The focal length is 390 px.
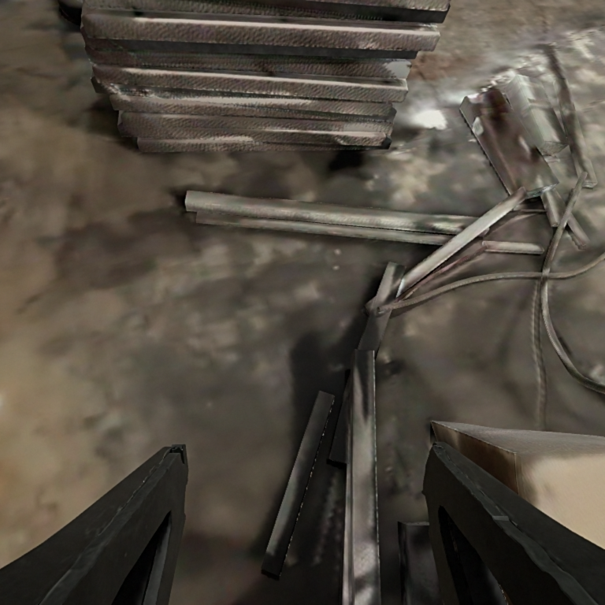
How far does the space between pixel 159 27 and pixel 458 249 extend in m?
0.347

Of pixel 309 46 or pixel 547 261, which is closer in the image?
pixel 309 46

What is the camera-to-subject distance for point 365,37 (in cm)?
33.7

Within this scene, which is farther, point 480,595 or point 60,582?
point 480,595

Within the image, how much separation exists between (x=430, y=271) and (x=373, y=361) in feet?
0.456

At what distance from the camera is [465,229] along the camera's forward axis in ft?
1.422

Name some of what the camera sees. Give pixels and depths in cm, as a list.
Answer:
- dark grey metal bar [387,294]: 39.6 cm
- rusty offcut [485,115]: 50.6 cm
- thin metal offcut [592,180]: 50.2 cm
- grey metal channel bar [339,210]: 42.6 cm

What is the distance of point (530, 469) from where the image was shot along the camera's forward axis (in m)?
0.218

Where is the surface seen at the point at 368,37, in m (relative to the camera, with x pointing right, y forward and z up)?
(0.057, 0.338, 0.229)

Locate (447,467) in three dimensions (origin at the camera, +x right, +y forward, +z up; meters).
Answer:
(0.030, 0.080, -0.034)

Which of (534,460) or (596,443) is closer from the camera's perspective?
(534,460)

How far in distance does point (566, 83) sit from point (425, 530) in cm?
63.2

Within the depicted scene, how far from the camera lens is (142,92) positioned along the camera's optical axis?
37.9cm

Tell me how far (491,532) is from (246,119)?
43.3cm

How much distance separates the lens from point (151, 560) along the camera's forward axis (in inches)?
3.13

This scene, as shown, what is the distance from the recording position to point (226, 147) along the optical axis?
44.8cm

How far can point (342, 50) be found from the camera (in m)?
0.359

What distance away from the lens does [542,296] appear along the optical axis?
41.9 cm
